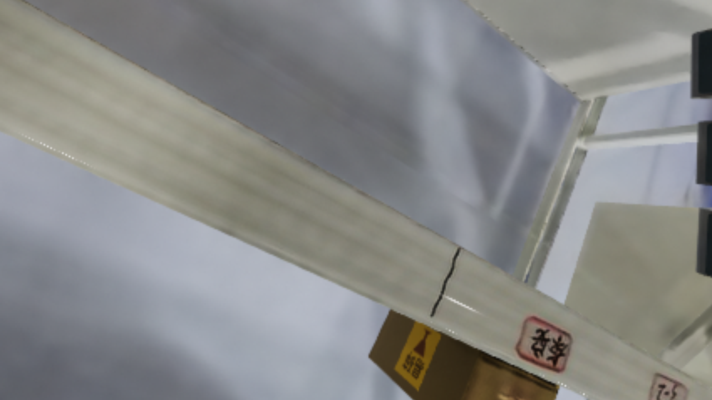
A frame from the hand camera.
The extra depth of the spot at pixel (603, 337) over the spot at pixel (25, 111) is 11.4 cm.
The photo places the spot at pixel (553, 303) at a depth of 30.7 cm.
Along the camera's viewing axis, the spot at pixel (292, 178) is 24.6 cm out.
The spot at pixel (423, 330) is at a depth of 37.7 cm.
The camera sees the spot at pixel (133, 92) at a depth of 22.1 cm.
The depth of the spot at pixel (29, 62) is 20.9 cm.
